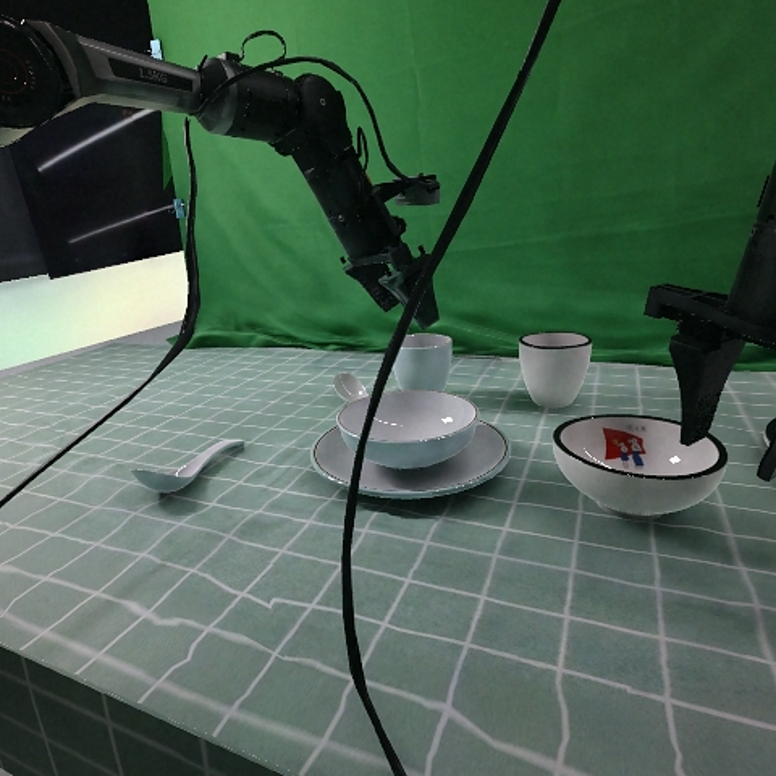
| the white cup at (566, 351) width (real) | 6.6 cm. |
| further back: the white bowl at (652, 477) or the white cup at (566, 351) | The white cup. |
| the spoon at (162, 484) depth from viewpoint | 44.7 cm. |
